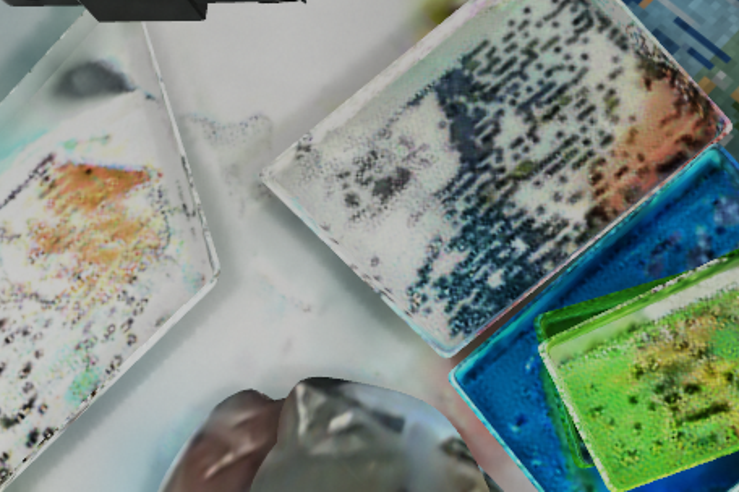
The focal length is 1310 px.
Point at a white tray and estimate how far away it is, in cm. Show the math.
Location: (467, 143)
Edges: (351, 268), (646, 27)
Span in the image = sqrt((646 - 351)^2 + (268 - 27)^2) = 381 px
True span ≈ 11.8 cm
Distance from the camera = focal length * true span / span in the image = 1310 * 11.8 / 381 = 40.6 cm
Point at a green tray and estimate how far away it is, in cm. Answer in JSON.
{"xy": [653, 405], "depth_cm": 35.9}
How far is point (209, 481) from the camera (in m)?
0.378
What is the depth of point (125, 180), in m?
0.414
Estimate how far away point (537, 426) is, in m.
0.374
